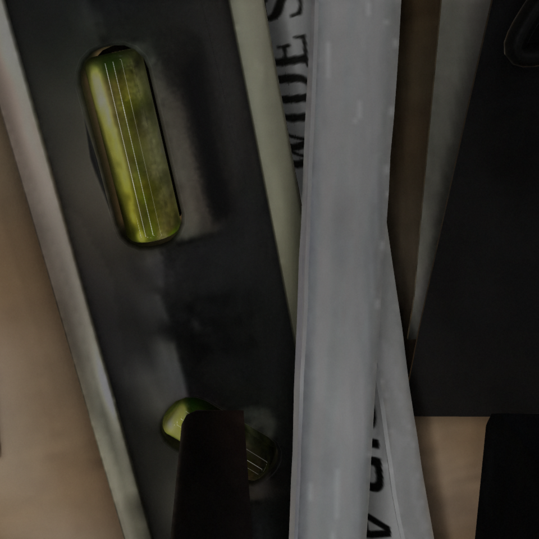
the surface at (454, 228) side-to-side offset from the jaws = Right: 2 cm
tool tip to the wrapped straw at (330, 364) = 3 cm
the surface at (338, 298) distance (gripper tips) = 3 cm
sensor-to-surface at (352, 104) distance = 11 cm
